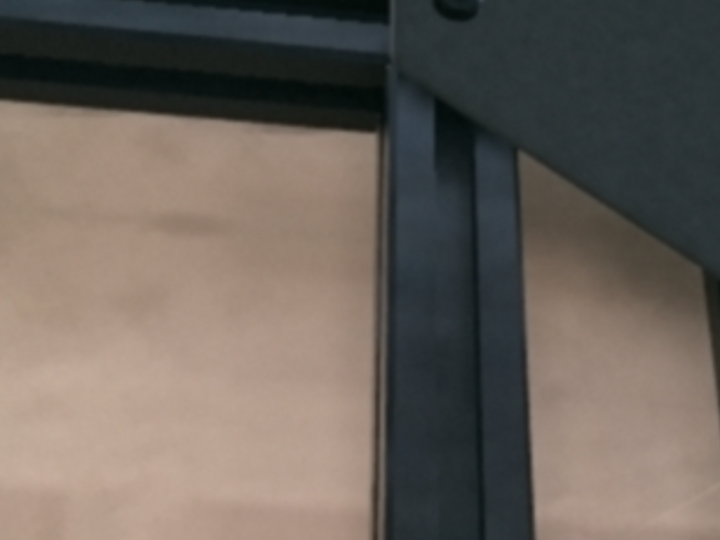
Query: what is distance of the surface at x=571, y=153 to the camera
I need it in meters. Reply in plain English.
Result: I'd estimate 0.192 m.
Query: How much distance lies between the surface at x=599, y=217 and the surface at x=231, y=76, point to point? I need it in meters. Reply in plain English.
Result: About 0.065 m, straight-line.
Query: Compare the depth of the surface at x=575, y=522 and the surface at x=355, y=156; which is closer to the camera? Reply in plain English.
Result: The surface at x=575, y=522 is closer to the camera.
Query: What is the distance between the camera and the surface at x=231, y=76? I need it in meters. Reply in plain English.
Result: Roughly 0.213 m.
